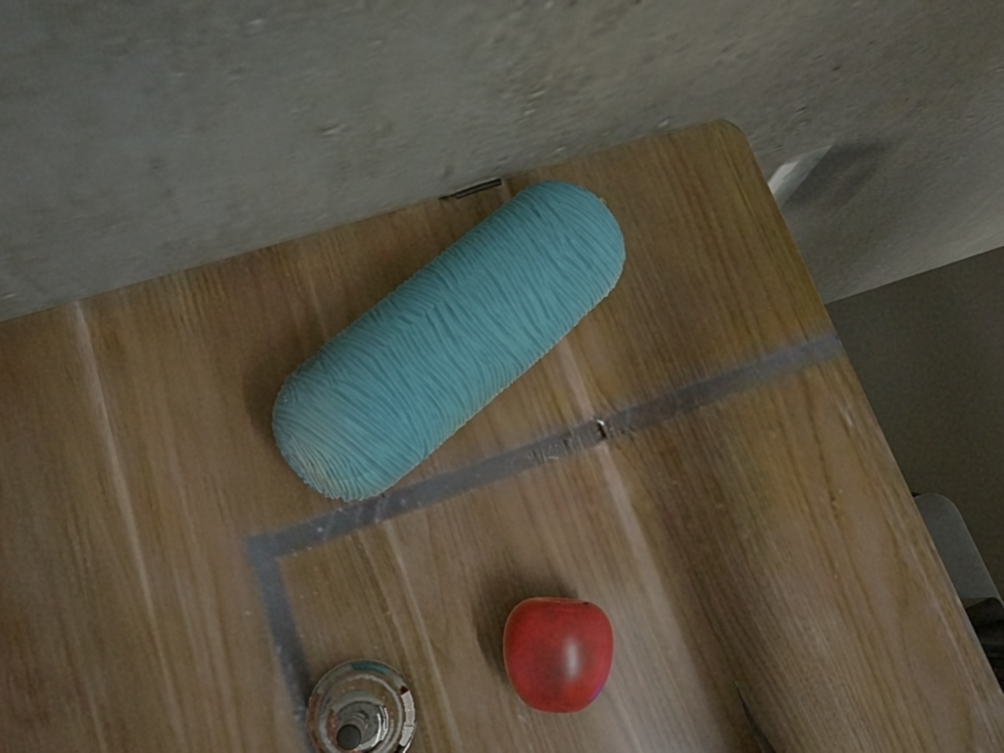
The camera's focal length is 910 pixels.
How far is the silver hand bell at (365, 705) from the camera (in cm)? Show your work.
Physical size ≈ 7.5 cm
Endpoints: (307, 705), (416, 705)
Apparent size = 416 − 307 = 109 px
Depth = focal length × physical size ÷ apparent size = 910 × 7.5 ÷ 109 = 62.6 cm
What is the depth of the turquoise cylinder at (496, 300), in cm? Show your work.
Physical size ≈ 28.2 cm
Endpoints: (292, 469), (608, 208)
Apparent size = √((608 − 292)² + (469 − 208)²) = 410 px
Depth = focal length × physical size ÷ apparent size = 910 × 28.2 ÷ 410 = 62.6 cm
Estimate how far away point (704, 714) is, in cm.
65.0
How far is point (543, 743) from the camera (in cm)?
63.5
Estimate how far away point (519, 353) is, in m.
0.63
